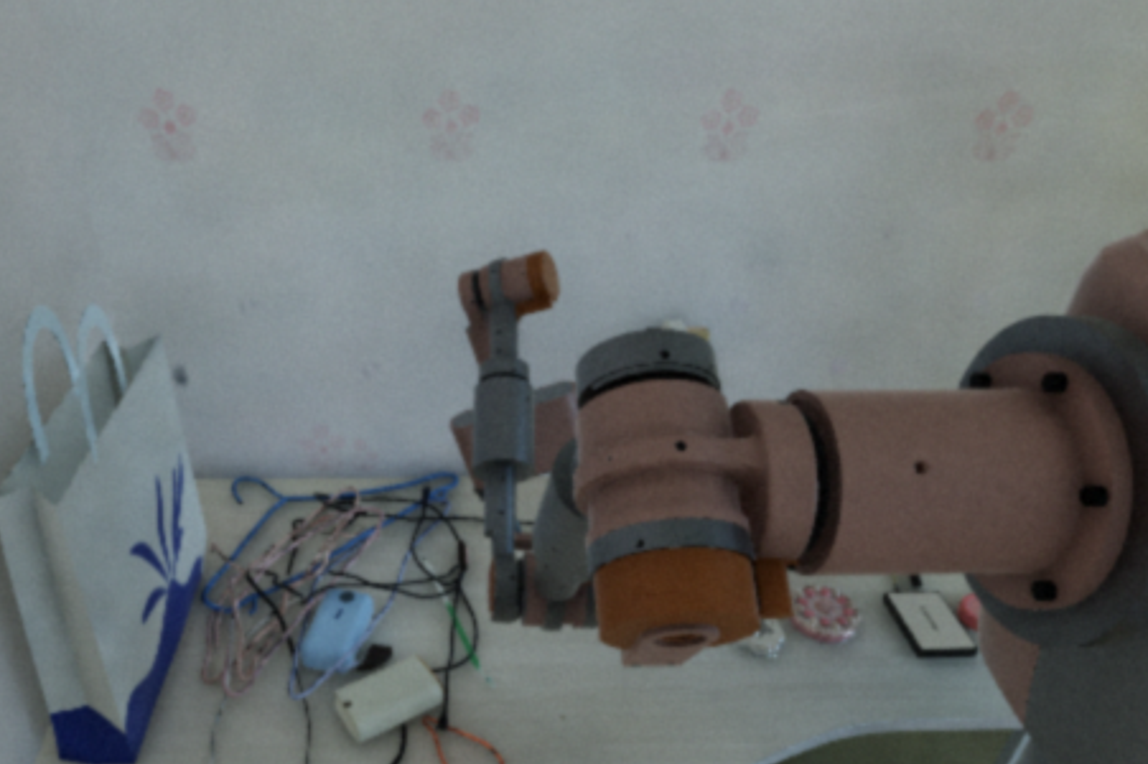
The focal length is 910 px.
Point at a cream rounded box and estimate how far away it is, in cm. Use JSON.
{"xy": [367, 719], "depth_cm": 95.3}
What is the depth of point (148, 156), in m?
1.076
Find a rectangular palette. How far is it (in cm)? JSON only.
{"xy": [932, 632], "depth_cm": 108.6}
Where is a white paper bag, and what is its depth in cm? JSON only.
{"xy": [95, 523], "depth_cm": 83.1}
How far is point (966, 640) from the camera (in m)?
1.077
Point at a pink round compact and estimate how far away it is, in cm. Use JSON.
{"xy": [833, 612], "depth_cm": 109.9}
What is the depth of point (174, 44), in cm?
100.7
